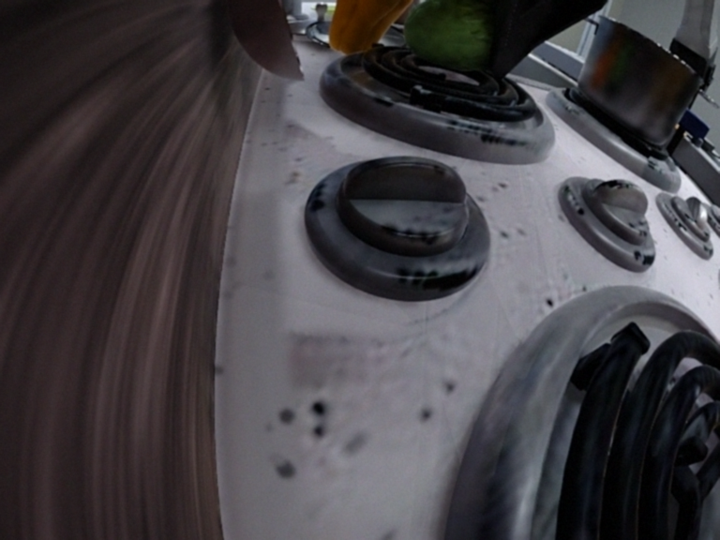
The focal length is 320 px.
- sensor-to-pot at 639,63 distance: 11.4 centimetres
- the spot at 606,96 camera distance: 14.8 centimetres
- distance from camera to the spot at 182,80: 4.3 centimetres
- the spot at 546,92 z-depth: 21.9 centimetres
